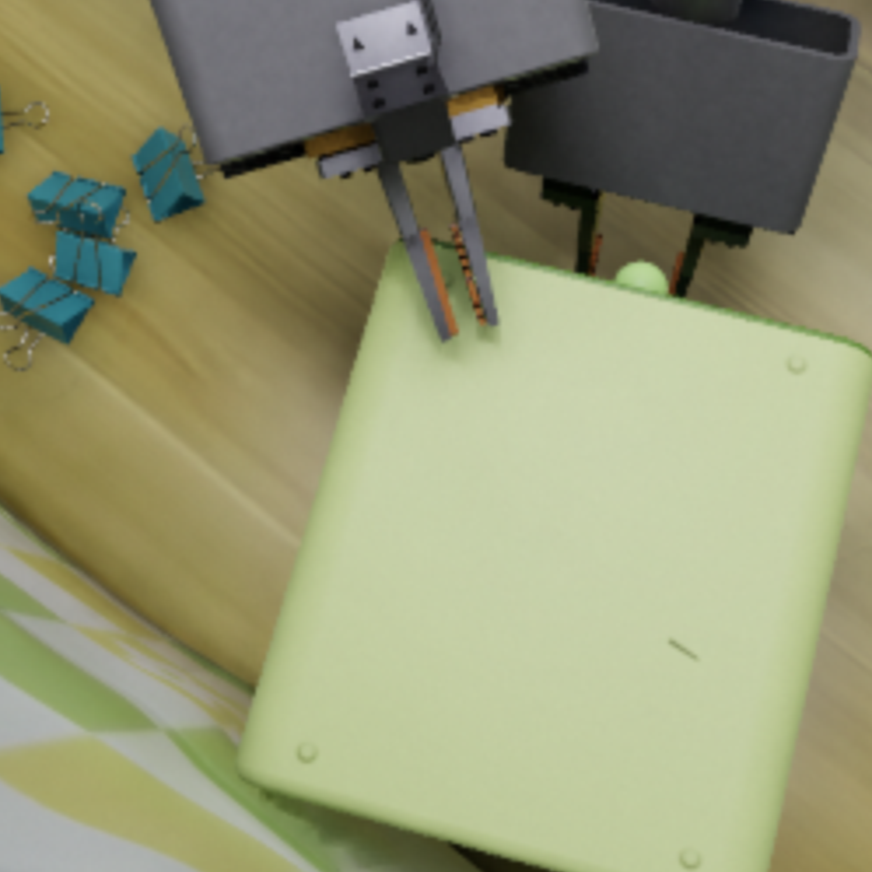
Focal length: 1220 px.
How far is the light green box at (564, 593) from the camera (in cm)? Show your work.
True size ≈ 22.9 cm
Edge pixels: (492, 853), (656, 266)
Size in pixels = sqrt((656 - 492)^2 + (853 - 266)^2) = 609 px
Distance = focal length * true size / size in pixels = 1220 * 22.9 / 609 = 45.9 cm
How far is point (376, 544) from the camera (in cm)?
44.0
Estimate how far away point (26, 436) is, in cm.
68.2
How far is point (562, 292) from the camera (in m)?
0.458
